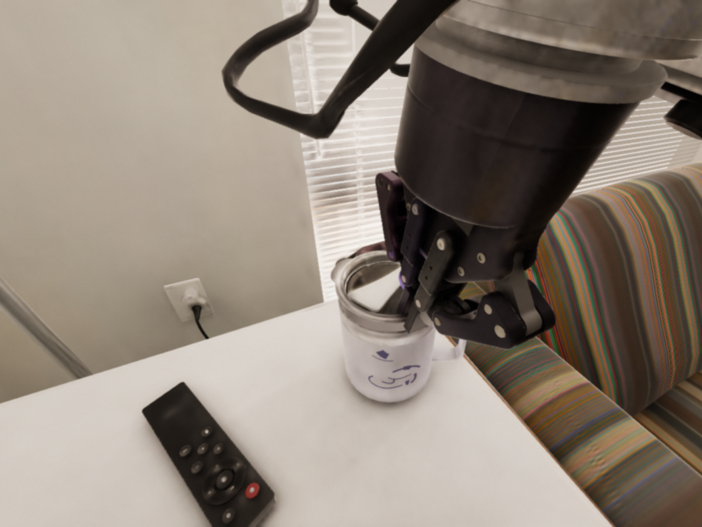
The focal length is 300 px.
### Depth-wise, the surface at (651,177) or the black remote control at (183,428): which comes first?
The black remote control at (183,428)

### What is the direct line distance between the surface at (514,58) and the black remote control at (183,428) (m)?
Approximately 0.334 meters

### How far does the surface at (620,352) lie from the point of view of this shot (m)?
Approximately 0.422 meters

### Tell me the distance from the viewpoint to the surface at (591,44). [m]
Approximately 0.059 meters

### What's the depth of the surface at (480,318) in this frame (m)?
Approximately 0.132 meters

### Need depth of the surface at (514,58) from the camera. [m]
Approximately 0.075 meters

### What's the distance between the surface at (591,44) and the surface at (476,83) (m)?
Approximately 0.025 meters

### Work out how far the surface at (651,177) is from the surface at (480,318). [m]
Approximately 0.652 meters

